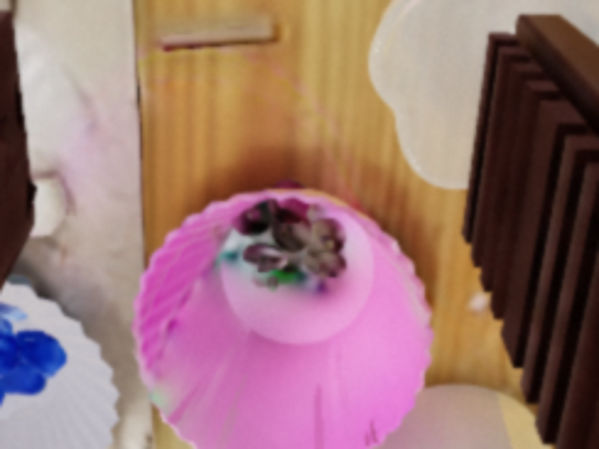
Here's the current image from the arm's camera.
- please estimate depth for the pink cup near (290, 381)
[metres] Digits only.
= 0.244
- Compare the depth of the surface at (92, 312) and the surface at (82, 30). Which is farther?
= surface at (92, 312)
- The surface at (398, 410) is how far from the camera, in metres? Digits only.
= 0.219
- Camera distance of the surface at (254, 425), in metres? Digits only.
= 0.237
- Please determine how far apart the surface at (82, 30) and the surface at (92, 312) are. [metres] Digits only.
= 0.083
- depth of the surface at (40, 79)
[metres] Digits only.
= 0.220
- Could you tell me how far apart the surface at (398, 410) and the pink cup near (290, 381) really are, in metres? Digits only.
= 0.037
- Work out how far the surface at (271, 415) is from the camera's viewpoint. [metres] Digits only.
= 0.238
